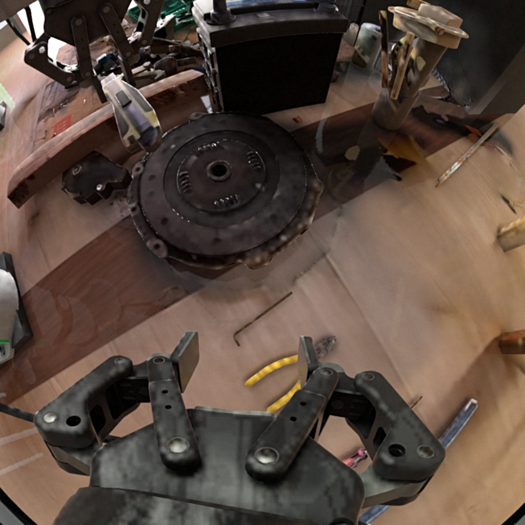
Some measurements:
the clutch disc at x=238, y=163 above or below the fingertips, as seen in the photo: above
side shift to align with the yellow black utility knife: left 5in
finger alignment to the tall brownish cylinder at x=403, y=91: right 9in, up 11in
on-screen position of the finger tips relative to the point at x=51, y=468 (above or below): above
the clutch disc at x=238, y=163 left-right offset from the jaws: left 1in
